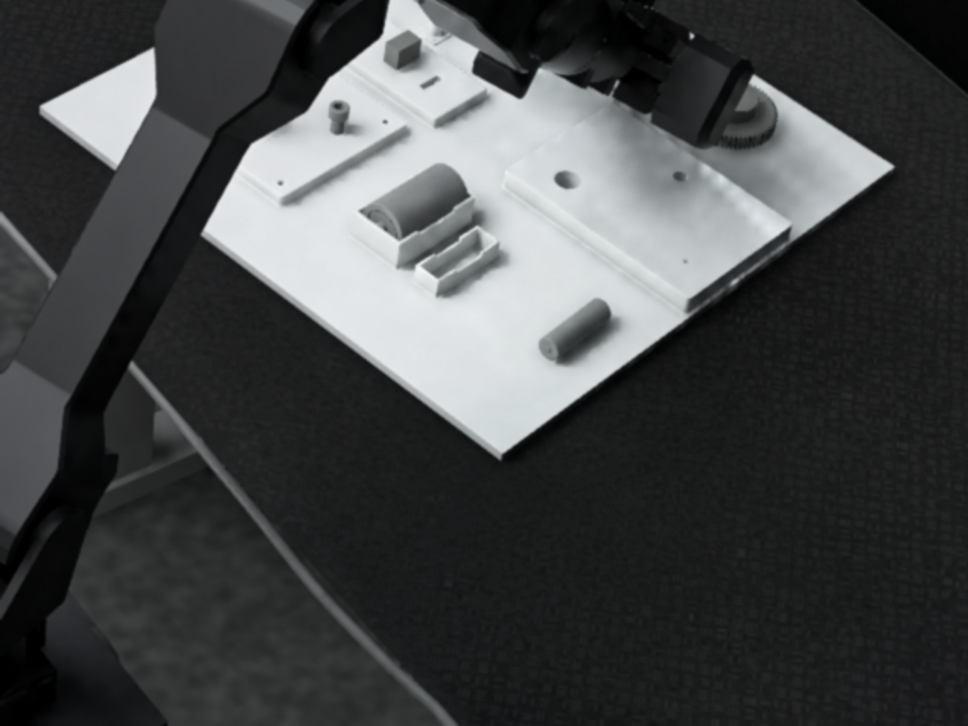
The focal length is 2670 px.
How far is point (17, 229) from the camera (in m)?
1.558
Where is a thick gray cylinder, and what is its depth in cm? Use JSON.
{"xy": [398, 216], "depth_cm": 157.4}
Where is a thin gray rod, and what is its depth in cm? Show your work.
Location: (586, 314)
Endpoints: (541, 354), (607, 304)
Size in the image = sqrt((607 - 541)^2 + (354 - 304)^2) = 83 px
Physical size ≈ 5.1 cm
Depth = focal length * physical size / size in the image = 2670 * 5.1 / 83 = 164.1 cm
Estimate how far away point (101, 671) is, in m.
1.341
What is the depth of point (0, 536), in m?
1.218
